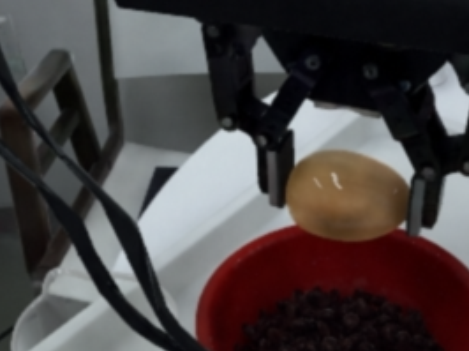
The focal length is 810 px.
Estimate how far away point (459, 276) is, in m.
0.47
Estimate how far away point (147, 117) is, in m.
1.57
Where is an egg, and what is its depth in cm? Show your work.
Position in the image: (367, 209)
Edge pixels: (347, 150), (347, 241)
Size in the image = 241 − 150 = 91 px
Actual size ≈ 4.5 cm
Distance = focal length × actual size ÷ size in the image = 810 × 4.5 ÷ 91 = 40.1 cm
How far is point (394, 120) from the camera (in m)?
0.35
